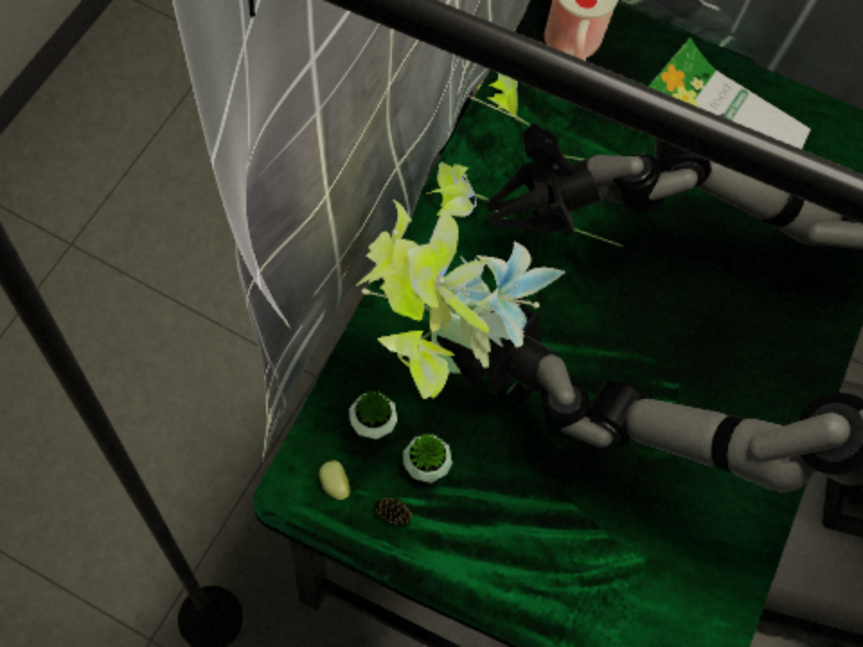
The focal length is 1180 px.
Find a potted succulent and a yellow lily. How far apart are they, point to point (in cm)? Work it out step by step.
Potted succulent: pixel (367, 423), depth ≈ 154.8 cm
Yellow lily: pixel (378, 248), depth ≈ 135.2 cm
Gap across the image ≈ 21.7 cm
Depth gap = 154.8 - 135.2 = 19.6 cm
Distance = √(gap across the image² + depth gap²) = √(21.7² + 19.6²) = 29.2 cm
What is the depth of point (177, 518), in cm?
227.3
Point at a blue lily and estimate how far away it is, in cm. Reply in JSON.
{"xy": [507, 284], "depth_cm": 143.3}
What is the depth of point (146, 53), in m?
2.69
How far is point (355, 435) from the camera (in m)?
1.59
